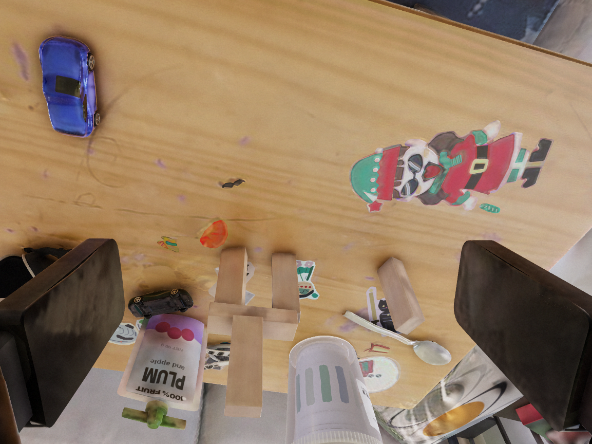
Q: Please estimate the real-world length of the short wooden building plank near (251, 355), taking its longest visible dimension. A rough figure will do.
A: around 0.08 m
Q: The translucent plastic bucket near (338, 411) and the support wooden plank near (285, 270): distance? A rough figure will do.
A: around 0.16 m
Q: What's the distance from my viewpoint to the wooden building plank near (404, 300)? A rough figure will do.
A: around 0.35 m
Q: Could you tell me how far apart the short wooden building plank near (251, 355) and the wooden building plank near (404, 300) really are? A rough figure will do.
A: around 0.16 m
